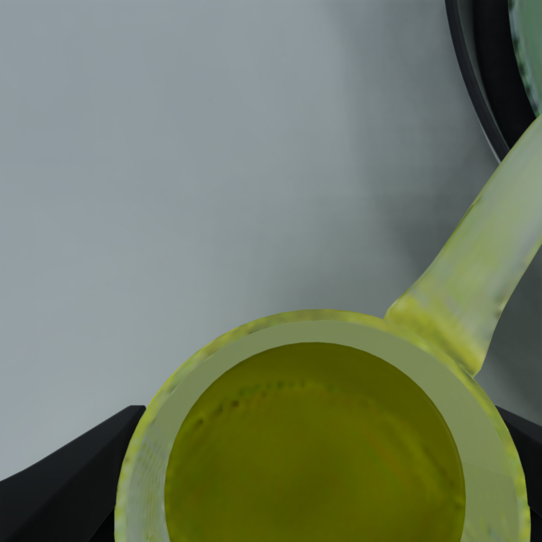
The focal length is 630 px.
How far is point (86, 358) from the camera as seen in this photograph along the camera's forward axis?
176 mm

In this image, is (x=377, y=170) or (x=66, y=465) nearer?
(x=66, y=465)

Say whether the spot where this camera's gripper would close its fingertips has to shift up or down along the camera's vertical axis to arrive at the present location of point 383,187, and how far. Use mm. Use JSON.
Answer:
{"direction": "up", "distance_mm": 53}

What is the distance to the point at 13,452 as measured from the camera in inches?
6.79

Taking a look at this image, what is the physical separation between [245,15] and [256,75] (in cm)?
1.9

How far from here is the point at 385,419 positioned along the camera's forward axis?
0.103 m

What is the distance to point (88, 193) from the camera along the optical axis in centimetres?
18.1

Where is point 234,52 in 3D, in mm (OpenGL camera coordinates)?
(-11, 65, -186)

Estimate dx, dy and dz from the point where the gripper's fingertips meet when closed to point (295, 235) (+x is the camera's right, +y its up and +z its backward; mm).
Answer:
(0, 39, -70)

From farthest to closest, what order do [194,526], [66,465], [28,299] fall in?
[28,299]
[194,526]
[66,465]

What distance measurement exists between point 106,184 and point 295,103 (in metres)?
0.060

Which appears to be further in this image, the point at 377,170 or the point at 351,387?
the point at 377,170

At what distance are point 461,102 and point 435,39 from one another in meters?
0.021

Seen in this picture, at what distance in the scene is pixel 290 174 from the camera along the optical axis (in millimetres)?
182

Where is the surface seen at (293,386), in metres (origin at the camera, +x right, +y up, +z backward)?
(0.004, -0.019, -0.103)

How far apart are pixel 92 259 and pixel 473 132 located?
11.7cm

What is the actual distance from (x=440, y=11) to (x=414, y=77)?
22mm

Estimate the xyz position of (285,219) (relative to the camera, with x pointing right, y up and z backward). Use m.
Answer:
(0.004, 0.015, -0.180)

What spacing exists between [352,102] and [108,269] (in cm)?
8.6

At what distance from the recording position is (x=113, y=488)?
0.085m

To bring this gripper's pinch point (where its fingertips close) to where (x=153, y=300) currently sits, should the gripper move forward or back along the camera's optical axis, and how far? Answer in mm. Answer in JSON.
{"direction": "forward", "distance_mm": 68}

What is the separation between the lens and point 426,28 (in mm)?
187

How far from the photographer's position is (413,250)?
179 millimetres

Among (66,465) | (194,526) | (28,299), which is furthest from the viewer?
(28,299)

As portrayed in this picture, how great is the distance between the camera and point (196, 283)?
7.01 inches

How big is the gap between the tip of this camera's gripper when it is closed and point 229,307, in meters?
0.073

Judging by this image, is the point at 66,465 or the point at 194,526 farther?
the point at 194,526
